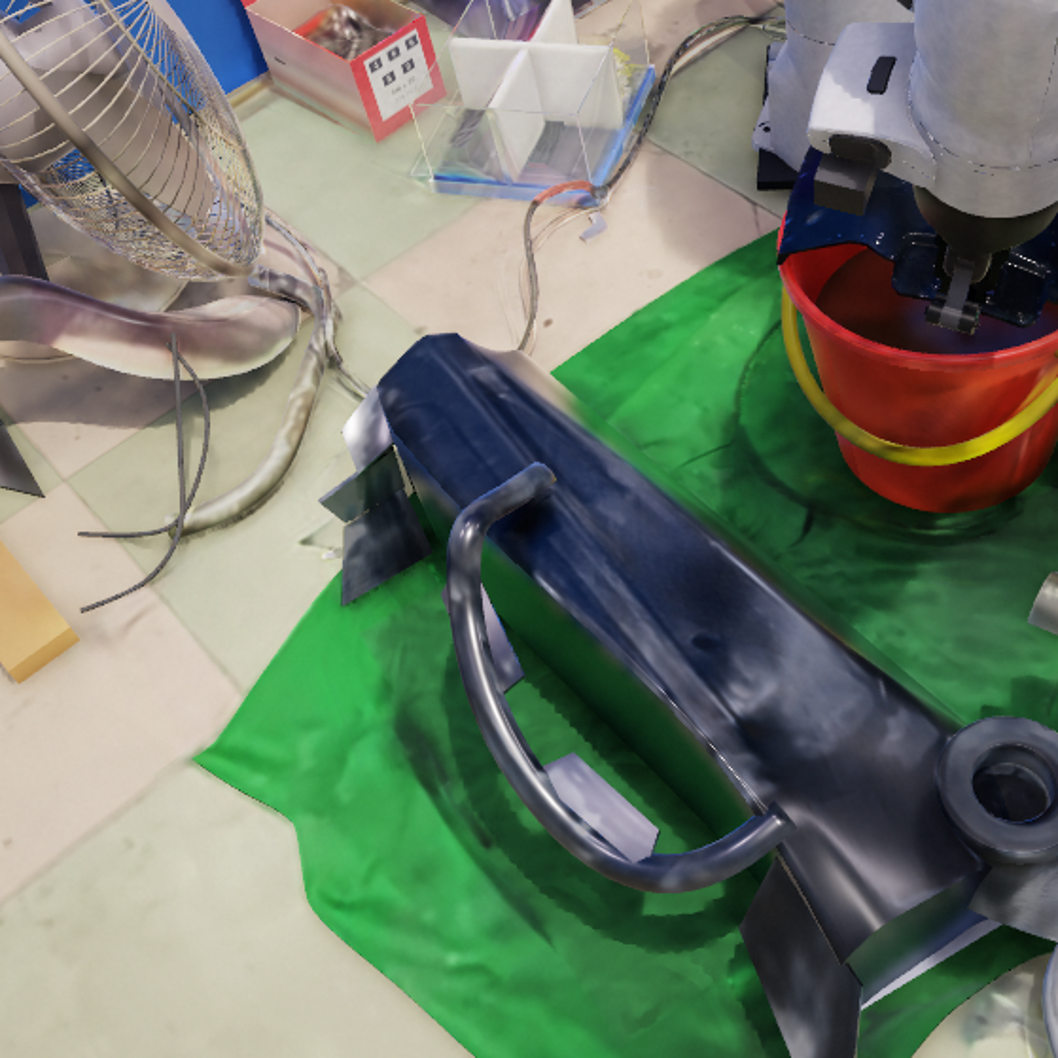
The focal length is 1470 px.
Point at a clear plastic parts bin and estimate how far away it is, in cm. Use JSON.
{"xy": [487, 110], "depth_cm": 126.8}
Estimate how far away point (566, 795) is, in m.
0.82
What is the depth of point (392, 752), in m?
0.97
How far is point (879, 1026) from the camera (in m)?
0.82
